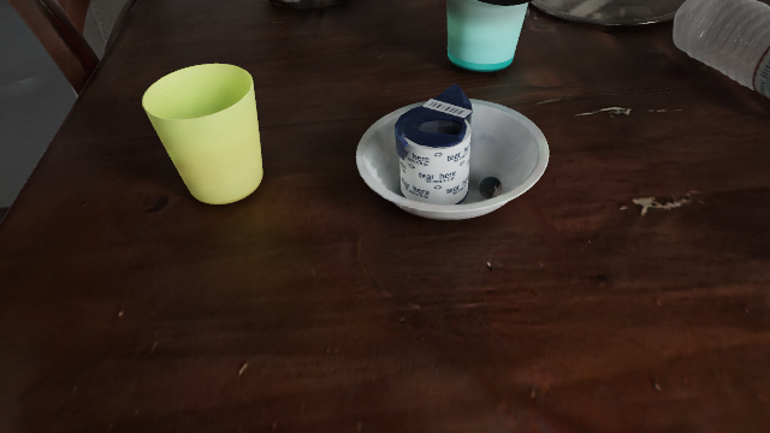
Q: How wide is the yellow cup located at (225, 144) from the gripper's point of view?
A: 3 inches
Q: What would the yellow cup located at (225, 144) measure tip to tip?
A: 4 inches
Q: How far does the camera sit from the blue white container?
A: 16 inches
